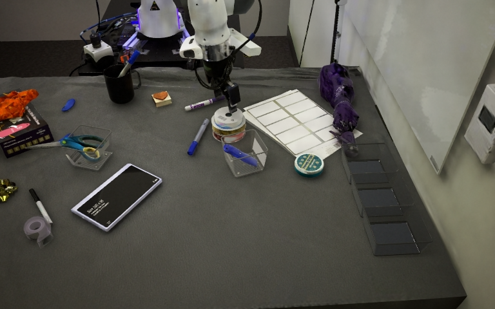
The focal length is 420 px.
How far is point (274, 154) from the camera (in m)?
1.186
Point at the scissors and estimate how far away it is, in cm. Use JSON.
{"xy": [71, 143], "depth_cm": 109.9}
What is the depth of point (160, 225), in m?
0.994
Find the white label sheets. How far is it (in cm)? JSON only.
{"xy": [298, 128], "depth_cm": 127.2}
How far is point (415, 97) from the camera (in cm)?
102.9
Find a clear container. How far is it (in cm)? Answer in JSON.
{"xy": [91, 160], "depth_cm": 109.4}
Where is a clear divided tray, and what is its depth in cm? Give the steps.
Pixel: (392, 206)
Edge pixels: (357, 207), (408, 189)
Size in pixels = sqrt((408 - 357)^2 + (207 - 189)^2) = 54 px
Real size ≈ 12.9 cm
Depth = focal length * real size / size in pixels = 420 * 12.9 / 54 = 100.3 cm
